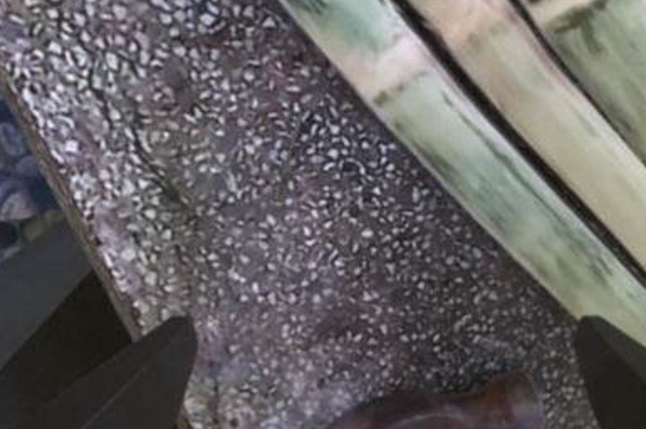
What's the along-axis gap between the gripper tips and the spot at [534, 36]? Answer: The spot at [534, 36]: 9.0 centimetres.
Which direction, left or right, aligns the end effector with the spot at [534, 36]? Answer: Hmm, right.
